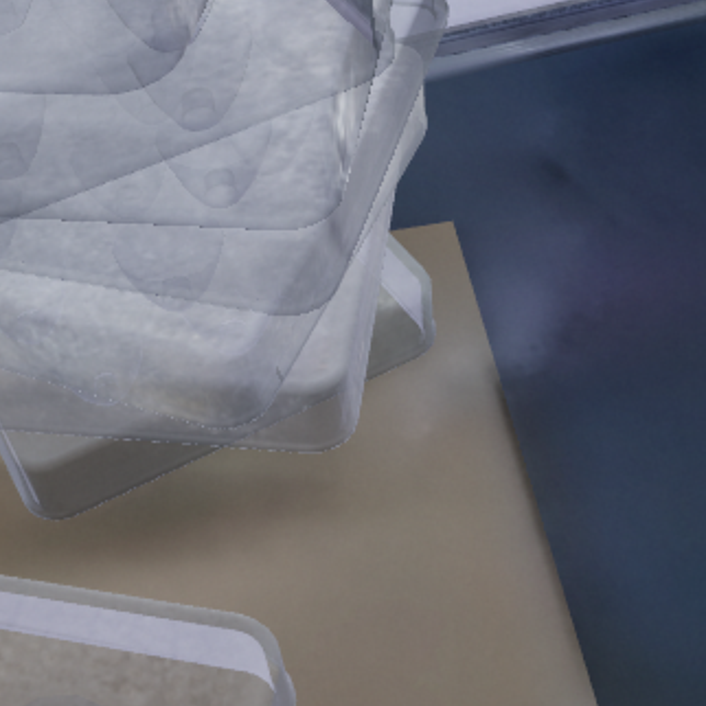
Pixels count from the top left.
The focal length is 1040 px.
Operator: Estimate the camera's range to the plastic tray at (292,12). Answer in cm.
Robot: roughly 15.5cm
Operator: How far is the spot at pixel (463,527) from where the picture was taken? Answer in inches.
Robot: roughly 8.4in
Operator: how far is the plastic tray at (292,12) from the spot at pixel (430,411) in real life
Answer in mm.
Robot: roughly 105mm
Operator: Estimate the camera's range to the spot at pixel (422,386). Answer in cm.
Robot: roughly 24.2cm
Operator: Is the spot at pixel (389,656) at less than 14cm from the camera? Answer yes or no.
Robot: no
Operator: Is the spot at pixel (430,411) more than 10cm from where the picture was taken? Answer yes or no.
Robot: yes
